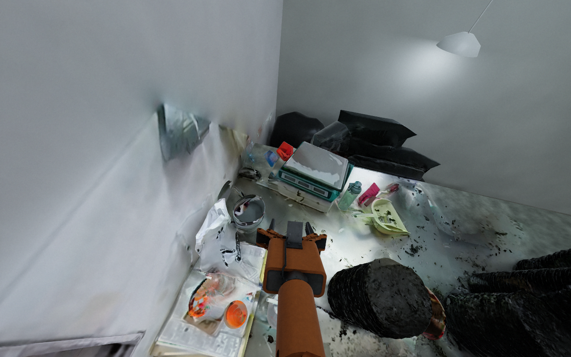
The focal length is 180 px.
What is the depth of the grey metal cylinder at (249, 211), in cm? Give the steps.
Actual size: about 19.5 cm
Edges: (249, 195), (249, 232)
Size in pixels = 232 - 195 = 37 px
Distance from the camera = focal length * actual size / size in pixels = 180 * 19.5 / 37 = 94.9 cm
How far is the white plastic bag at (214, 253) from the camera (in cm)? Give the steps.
Actual size: about 19.6 cm
Edges: (199, 261), (240, 242)
Size in pixels = sqrt((240 - 199)^2 + (261 - 242)^2) = 45 px
Distance from the camera = focal length * actual size / size in pixels = 180 * 19.6 / 45 = 78.4 cm
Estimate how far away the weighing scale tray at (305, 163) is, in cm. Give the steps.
Actual size: about 32.8 cm
Edges: (294, 153), (348, 177)
Size in pixels = sqrt((348 - 294)^2 + (177 - 153)^2) = 59 px
Distance from the camera = focal length * actual size / size in pixels = 180 * 32.8 / 59 = 100.1 cm
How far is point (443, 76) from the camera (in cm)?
141.9
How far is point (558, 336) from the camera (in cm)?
59.5
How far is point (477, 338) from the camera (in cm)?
70.3
